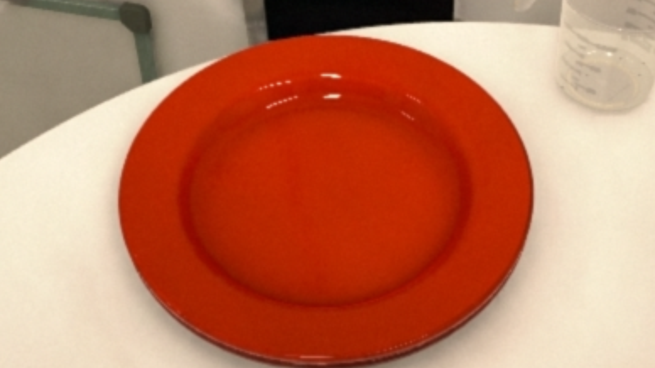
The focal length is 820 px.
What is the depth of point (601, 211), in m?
0.524
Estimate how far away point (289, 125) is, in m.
0.577
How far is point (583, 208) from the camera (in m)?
0.526
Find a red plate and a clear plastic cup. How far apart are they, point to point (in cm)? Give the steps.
Red plate: at (416, 194), depth ≈ 52.6 cm
Clear plastic cup: at (625, 51), depth ≈ 53.0 cm
Gap in the image plane ≈ 16.4 cm
Depth gap = 53.0 - 52.6 = 0.4 cm
Distance = √(gap in the image plane² + depth gap²) = √(16.4² + 0.4²) = 16.4 cm
